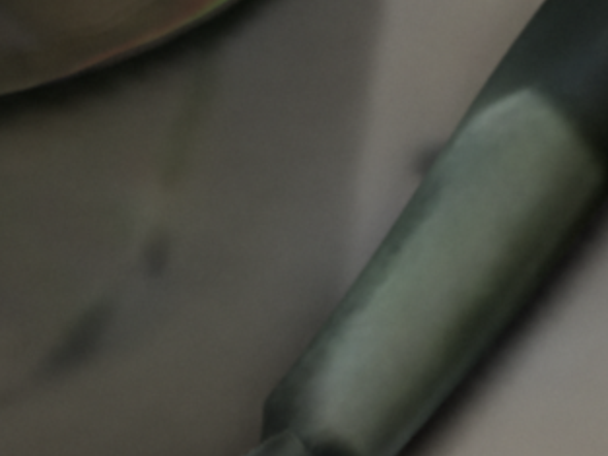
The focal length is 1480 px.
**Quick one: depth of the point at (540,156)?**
approximately 0.137 m

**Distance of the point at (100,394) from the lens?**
approximately 0.136 m

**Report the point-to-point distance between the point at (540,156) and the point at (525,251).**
approximately 0.010 m

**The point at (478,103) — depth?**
approximately 0.142 m

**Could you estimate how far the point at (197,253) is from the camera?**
approximately 0.142 m

